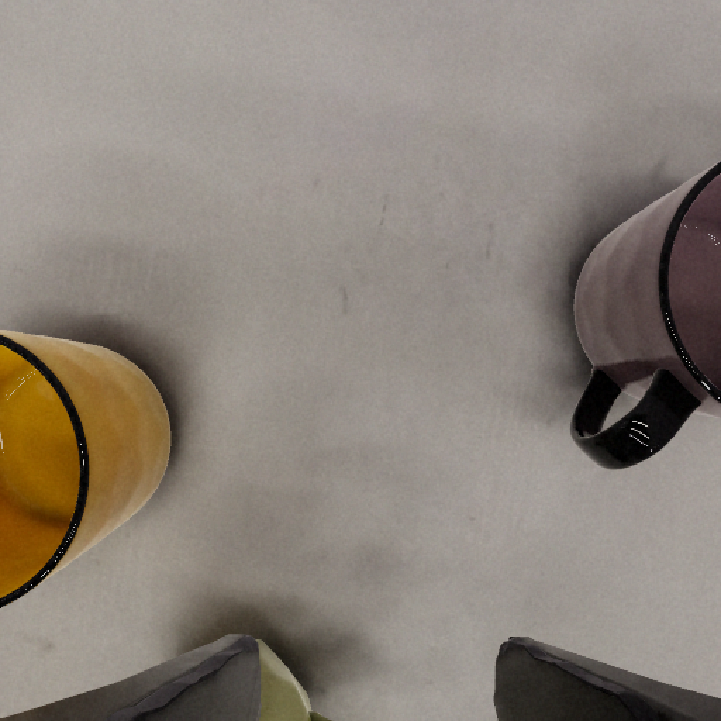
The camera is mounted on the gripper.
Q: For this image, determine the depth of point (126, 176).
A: 263 millimeters
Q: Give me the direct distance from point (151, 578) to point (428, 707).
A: 138 millimeters
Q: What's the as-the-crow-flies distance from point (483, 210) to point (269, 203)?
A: 97 millimeters
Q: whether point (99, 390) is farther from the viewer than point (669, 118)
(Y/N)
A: N
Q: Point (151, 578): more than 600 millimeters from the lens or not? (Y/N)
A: N
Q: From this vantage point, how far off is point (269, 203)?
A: 262 millimeters
